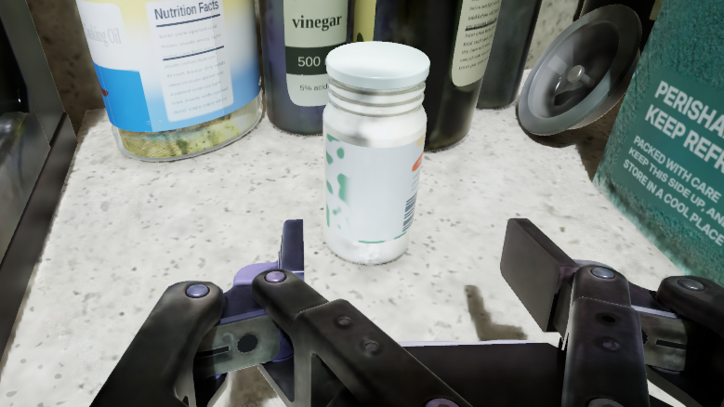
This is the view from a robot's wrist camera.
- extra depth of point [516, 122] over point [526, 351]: 28.5 cm.
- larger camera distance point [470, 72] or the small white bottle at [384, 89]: Point [470, 72].
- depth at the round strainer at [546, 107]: 38.0 cm.
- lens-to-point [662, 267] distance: 25.7 cm.
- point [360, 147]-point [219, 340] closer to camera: Point [219, 340].
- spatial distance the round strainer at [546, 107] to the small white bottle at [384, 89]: 23.4 cm.
